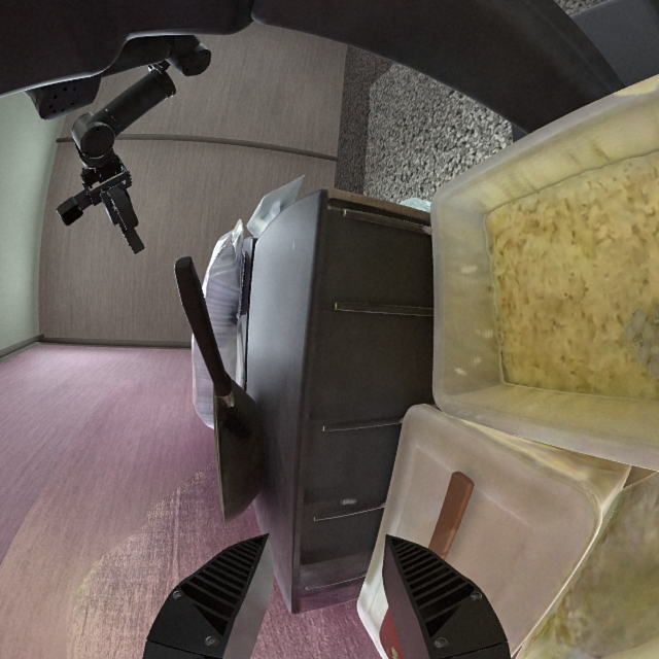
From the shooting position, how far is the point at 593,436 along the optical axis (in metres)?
0.123

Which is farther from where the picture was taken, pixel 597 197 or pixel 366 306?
pixel 366 306

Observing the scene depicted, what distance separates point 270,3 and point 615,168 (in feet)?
1.075

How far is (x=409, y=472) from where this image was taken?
26.2 cm

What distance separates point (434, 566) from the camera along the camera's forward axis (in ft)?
0.281

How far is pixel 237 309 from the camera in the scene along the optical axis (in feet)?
2.108

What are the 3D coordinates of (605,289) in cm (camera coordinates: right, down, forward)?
(18.4, -2.6, 15.8)

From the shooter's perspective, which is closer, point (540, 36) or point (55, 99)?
point (540, 36)

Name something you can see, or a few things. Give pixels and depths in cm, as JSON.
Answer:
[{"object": "food scraps", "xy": [654, 368], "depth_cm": 12.3}, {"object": "dark frying pan", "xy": [248, 461], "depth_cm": 37.1}, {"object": "red spatula", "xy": [455, 515], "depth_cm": 18.4}]

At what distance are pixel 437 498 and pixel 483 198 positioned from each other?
250 millimetres

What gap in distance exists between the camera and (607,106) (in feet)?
0.324

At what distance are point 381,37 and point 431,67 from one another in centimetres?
7.7

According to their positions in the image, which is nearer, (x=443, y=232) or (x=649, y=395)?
(x=649, y=395)

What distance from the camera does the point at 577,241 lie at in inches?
6.78

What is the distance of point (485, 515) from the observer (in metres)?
0.171

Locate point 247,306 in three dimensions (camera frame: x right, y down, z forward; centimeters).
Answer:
(-15.2, -4.3, 58.4)

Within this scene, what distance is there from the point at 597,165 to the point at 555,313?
11.7 centimetres

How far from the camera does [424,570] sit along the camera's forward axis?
0.084 meters
